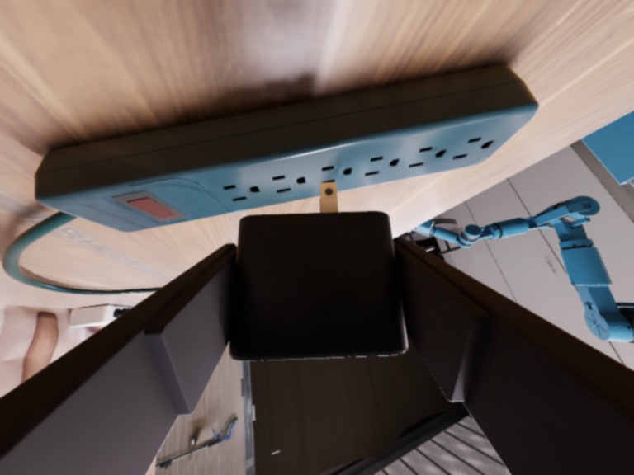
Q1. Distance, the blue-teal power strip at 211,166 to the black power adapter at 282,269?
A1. 7.0 centimetres

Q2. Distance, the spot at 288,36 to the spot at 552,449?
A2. 13.0 centimetres

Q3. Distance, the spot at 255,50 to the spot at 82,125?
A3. 9.6 centimetres

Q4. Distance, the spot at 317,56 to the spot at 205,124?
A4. 6.6 centimetres

